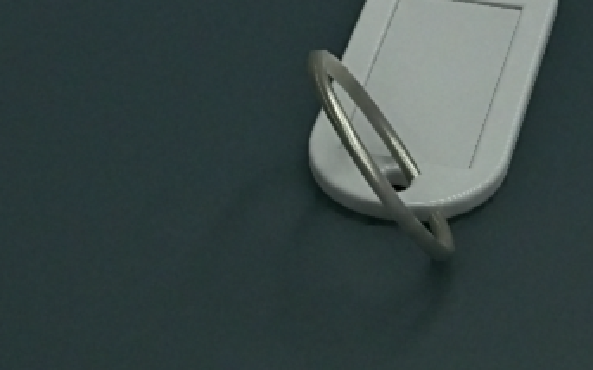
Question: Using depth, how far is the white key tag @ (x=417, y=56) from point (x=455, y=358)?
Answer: 4.7 centimetres

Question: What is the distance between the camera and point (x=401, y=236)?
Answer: 24.8 centimetres

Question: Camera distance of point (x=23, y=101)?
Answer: 26.8 centimetres

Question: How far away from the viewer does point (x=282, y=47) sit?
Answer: 27.4 centimetres

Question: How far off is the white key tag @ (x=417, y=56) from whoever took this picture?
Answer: 26.8 centimetres

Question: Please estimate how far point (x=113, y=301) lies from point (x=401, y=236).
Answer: 3.2 centimetres

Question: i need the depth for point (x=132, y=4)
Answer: 28.1 centimetres

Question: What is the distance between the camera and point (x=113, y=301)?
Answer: 24.2 centimetres

